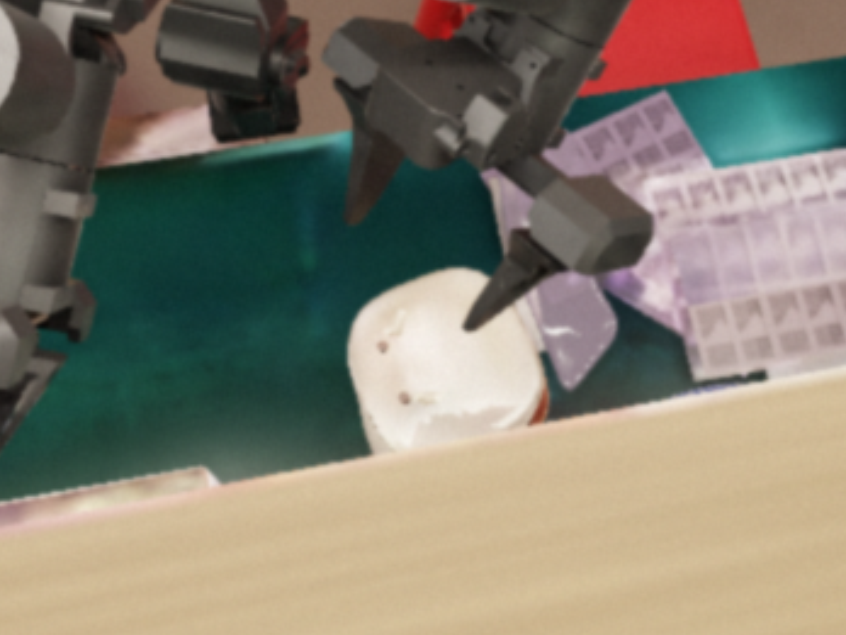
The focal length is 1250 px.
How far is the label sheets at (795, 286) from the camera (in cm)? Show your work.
Real size ≈ 10.4 cm
Endpoints: (782, 217), (808, 354)
Size in pixels = √((808 − 782)² + (354 − 217)²) = 139 px
Depth = focal length × real size ÷ size in pixels = 1250 × 10.4 ÷ 139 = 93.5 cm
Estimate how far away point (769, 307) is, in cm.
90.2
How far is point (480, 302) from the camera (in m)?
0.61
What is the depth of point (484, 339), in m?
0.71
